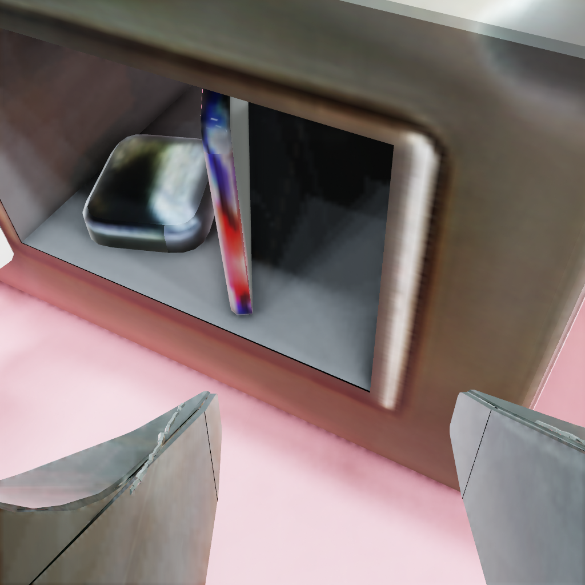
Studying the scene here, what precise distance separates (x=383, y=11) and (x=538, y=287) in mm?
63

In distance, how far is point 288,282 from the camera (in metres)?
0.231

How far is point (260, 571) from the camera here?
8.17 inches

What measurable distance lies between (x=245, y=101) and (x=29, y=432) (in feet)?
0.485

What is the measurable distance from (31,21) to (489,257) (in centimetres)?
11.5

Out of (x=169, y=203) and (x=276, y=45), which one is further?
(x=169, y=203)

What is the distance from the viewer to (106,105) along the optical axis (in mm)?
261

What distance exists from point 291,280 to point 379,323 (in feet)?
0.202

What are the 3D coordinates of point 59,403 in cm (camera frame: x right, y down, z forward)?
(-8.4, 4.0, 24.8)

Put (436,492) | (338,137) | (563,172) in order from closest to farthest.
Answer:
(563,172)
(436,492)
(338,137)

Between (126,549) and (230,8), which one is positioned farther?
(230,8)

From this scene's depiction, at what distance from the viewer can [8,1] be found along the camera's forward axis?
0.511 feet

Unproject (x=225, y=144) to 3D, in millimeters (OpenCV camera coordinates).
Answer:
(-16, -36, 168)

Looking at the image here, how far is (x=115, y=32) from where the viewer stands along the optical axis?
5.76 inches

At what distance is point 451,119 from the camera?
4.77 inches

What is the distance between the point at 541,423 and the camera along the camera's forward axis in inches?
3.51

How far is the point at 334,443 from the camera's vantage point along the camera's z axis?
0.234m
